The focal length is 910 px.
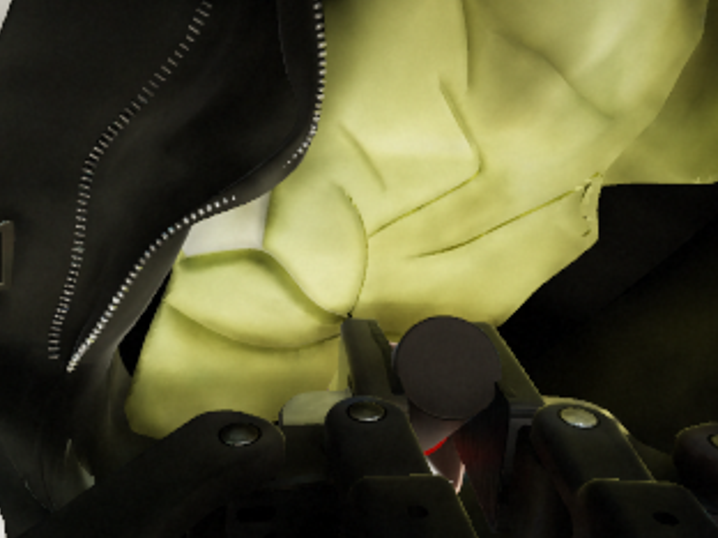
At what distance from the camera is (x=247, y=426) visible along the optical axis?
0.389 feet

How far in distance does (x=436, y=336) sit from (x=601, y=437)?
0.031m

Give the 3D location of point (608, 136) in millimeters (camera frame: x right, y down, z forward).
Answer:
(71, -38, 268)

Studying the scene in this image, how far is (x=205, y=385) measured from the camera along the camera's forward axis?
0.309 meters

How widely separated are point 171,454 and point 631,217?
255mm

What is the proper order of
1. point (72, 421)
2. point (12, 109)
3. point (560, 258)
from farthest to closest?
point (560, 258)
point (72, 421)
point (12, 109)

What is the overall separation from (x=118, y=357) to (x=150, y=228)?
0.086 m

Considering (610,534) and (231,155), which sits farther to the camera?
(231,155)

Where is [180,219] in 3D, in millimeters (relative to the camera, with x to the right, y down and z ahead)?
(-51, -14, 253)

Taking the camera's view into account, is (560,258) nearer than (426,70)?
No

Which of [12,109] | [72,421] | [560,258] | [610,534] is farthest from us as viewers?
[560,258]

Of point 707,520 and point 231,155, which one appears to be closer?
point 707,520

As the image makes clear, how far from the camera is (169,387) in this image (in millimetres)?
303

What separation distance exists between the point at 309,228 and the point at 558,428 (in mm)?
169

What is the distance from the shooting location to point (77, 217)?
0.243 metres

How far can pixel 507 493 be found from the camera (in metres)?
0.141

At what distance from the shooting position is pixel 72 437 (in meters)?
0.259

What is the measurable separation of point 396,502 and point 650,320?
0.785 feet

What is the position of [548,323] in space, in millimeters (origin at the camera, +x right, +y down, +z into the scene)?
(71, 20, 354)

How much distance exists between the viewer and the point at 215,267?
300mm

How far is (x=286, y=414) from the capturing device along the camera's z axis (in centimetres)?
13.7

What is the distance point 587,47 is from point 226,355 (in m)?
0.152

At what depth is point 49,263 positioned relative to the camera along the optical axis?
0.245 m
